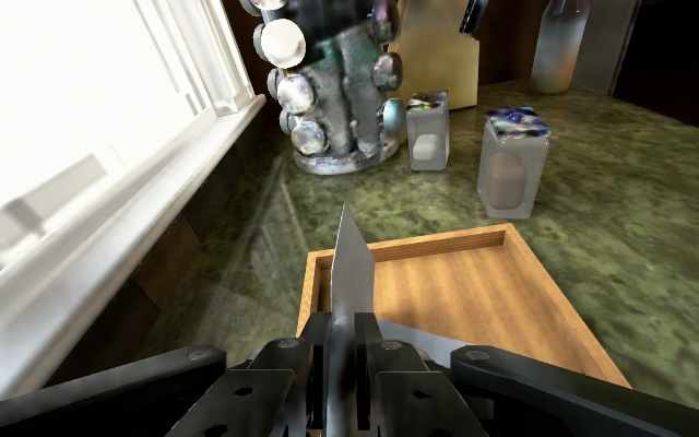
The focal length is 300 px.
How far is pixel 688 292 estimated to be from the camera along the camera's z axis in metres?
0.209

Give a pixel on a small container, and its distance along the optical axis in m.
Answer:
(435, 150), 0.382 m

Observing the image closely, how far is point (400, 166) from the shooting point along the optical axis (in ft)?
1.412

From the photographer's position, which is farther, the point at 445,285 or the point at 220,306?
the point at 220,306

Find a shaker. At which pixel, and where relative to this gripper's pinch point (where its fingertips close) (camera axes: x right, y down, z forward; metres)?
(511, 192), offset (0.152, -0.070, 0.164)

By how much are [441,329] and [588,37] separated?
0.670m

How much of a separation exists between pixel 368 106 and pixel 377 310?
0.940 feet

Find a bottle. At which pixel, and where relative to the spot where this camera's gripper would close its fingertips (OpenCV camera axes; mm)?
(565, 46), offset (355, -328, 379)

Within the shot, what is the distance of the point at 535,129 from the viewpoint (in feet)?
0.804

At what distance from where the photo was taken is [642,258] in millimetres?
237

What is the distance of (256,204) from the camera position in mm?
419

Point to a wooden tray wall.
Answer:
[576,328]

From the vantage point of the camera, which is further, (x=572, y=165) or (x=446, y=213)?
(x=572, y=165)

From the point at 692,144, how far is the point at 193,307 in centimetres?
56.6

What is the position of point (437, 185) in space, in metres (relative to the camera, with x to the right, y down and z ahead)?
(0.109, -0.041, 0.374)

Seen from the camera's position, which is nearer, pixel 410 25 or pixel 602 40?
pixel 410 25

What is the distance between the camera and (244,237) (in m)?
0.361

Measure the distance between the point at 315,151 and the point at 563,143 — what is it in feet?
1.080

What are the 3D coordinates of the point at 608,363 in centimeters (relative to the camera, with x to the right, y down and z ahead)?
(13.8, 7.7, 16.1)

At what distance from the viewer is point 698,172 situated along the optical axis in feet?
1.002

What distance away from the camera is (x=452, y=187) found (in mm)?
364
